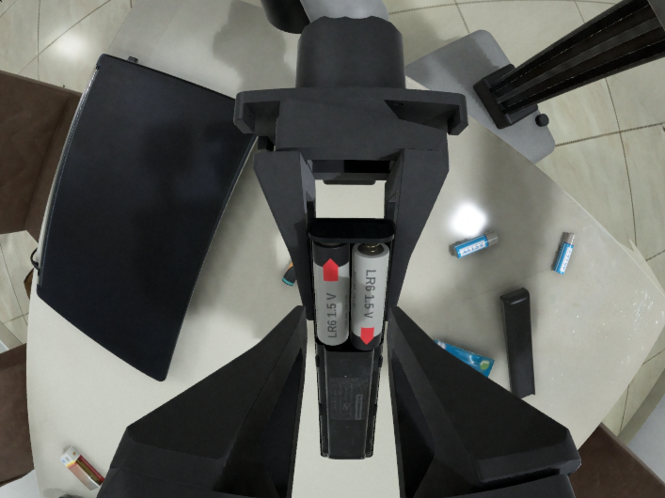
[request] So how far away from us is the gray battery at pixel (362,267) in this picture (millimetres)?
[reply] Roughly 124 millimeters
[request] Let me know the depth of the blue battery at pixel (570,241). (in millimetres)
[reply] Roughly 323 millimeters
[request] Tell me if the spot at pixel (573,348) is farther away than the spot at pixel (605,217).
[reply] No
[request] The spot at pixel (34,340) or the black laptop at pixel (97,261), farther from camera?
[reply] The spot at pixel (34,340)
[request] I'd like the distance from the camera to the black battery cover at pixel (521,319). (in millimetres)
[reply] Roughly 339 millimeters
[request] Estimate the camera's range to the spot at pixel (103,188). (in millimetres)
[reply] Roughly 320 millimeters
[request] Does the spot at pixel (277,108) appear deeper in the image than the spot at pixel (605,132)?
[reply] No
